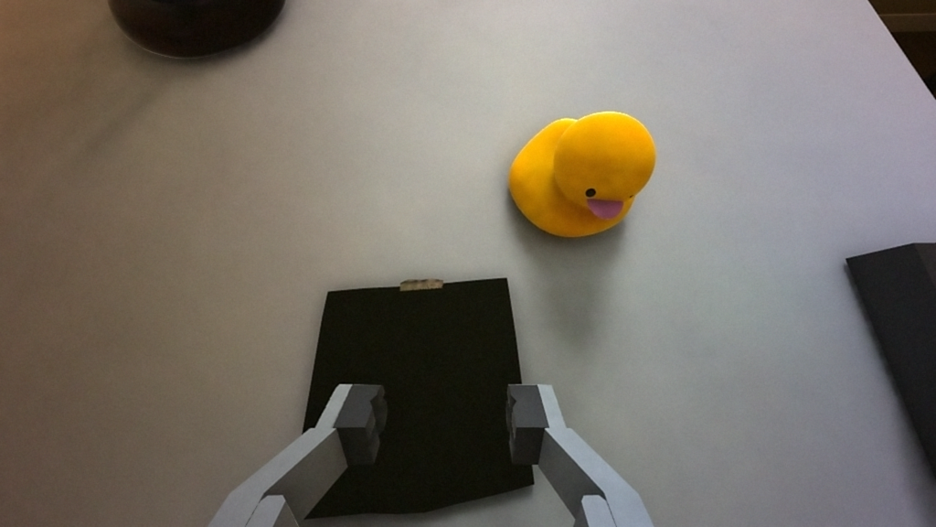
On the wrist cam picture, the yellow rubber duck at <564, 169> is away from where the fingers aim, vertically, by 2.8 in up.
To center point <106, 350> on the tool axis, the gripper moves 6.8 in left and 0.5 in down.
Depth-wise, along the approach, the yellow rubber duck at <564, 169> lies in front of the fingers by 2.2 in.
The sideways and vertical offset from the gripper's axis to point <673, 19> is 6.6 in right and 6.5 in up.
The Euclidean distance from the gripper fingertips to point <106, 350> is 7.0 in.
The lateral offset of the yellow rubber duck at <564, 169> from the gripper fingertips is 2.0 in right.
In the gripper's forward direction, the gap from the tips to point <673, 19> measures 8.1 in.
